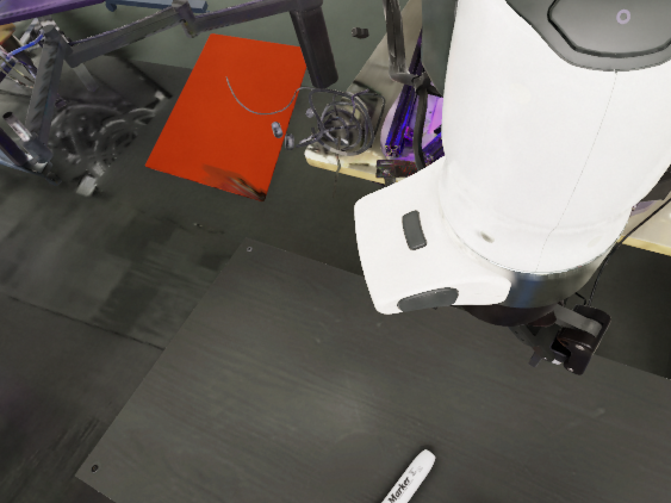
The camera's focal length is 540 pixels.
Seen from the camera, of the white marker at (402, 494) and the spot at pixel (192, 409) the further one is the spot at pixel (192, 409).
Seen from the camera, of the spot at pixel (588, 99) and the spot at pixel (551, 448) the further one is the spot at pixel (551, 448).
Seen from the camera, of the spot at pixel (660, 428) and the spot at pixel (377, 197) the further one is the spot at pixel (660, 428).
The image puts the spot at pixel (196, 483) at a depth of 635 mm.
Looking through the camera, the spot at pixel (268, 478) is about 620 mm away.
